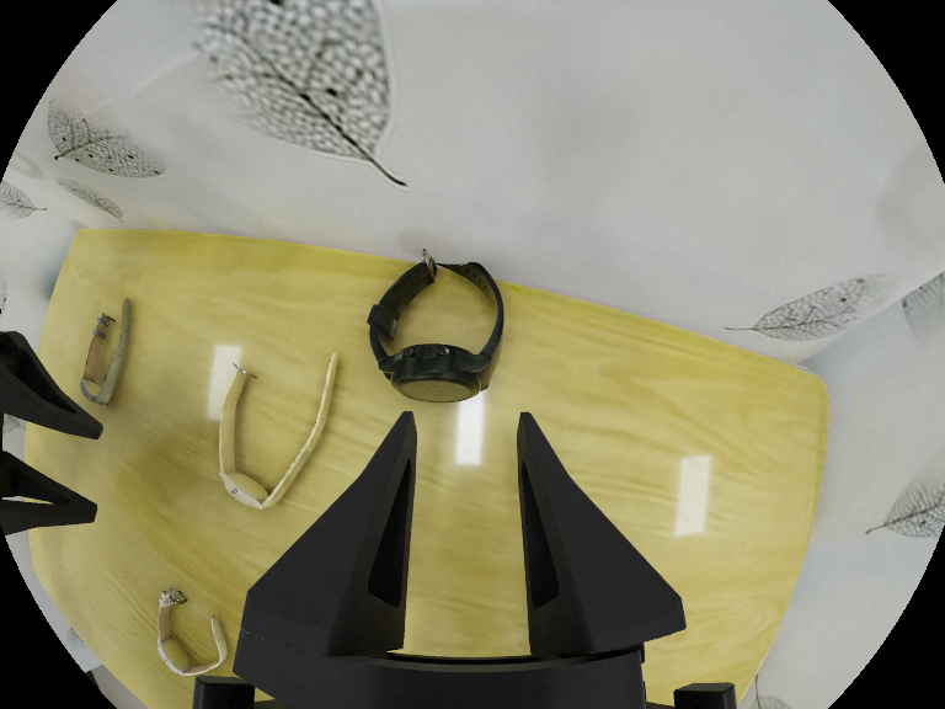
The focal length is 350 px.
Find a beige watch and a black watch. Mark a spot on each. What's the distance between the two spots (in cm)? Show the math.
Beige watch: pixel (238, 483), depth ≈ 16.9 cm
Black watch: pixel (428, 374), depth ≈ 15.9 cm
Difference across the image ≈ 14.3 cm
Depth difference = 16.9 - 15.9 = 1.0 cm
Total distance = √(difference across the image² + depth difference²) = √(14.3² + 1.0²) = 14.3 cm
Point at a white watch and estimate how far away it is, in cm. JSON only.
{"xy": [167, 601], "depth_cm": 15.7}
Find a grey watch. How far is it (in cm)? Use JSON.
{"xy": [96, 393], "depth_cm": 18.7}
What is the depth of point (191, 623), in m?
0.162
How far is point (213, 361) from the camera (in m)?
0.211
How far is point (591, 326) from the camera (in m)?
0.216
